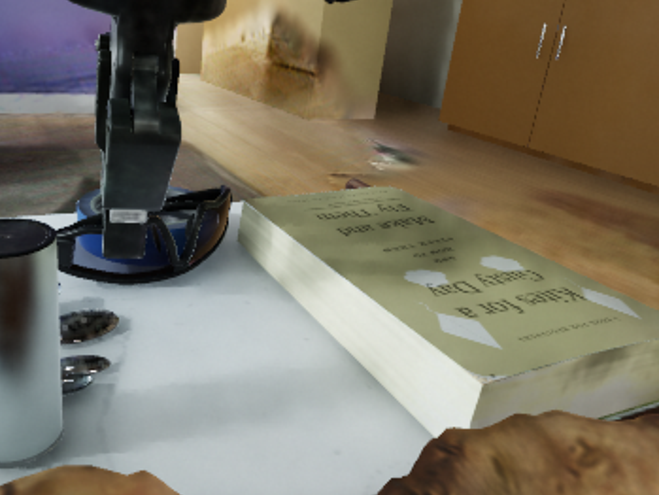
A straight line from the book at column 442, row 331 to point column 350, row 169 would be 202.0 cm long.
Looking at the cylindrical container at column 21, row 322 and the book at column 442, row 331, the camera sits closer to the cylindrical container.
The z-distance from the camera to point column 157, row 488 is 13.1 cm.
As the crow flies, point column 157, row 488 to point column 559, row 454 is 11.0 cm.
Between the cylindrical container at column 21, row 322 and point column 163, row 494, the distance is 7.6 cm.
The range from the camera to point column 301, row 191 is 189.2 cm.
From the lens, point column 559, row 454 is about 17.3 cm away.
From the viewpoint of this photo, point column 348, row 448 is 22.9 cm away.
